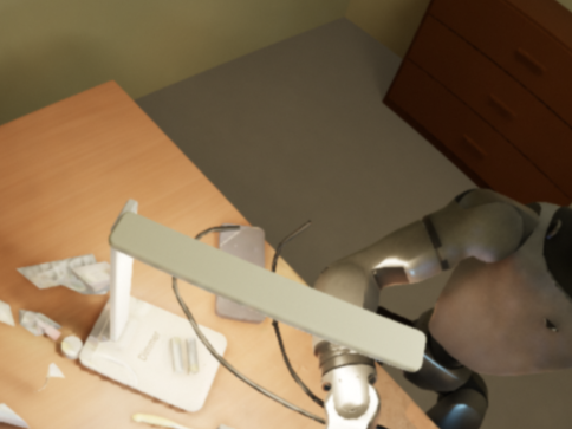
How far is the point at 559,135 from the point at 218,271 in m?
1.882

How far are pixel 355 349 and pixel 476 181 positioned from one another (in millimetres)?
2032

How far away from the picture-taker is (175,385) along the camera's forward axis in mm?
642

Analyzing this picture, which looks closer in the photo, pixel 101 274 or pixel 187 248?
pixel 187 248

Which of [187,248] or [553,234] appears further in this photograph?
[553,234]

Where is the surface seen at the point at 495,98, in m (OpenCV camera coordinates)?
(0.896, -0.450, 1.952)

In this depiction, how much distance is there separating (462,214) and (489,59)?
5.417 ft

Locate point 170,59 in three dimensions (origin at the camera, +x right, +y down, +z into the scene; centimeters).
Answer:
(-46.5, -64.1, 195.9)

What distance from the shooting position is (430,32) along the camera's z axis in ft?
6.640

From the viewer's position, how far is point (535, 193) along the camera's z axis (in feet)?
6.687

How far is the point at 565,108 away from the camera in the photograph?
176.8 centimetres

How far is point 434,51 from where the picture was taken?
6.761 feet

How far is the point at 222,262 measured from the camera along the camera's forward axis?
426 millimetres

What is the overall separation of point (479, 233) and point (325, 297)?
20.3cm

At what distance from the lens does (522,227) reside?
0.528 meters

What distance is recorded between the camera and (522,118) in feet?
6.316
